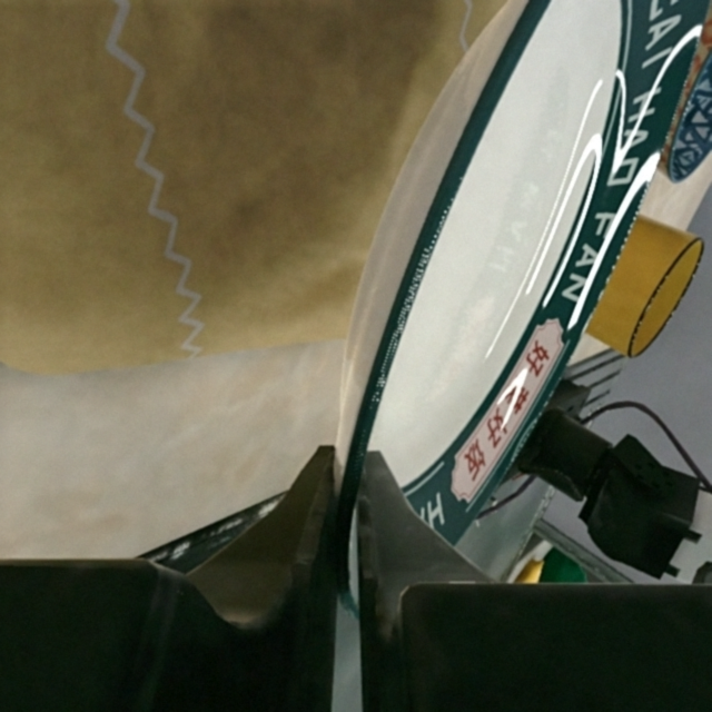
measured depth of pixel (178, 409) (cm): 28.3
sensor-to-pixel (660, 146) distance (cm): 23.8
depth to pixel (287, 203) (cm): 25.1
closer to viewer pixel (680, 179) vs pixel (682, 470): pixel (680, 179)
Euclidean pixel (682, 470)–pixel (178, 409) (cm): 79.0
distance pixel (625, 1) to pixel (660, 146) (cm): 7.2
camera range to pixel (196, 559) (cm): 35.2
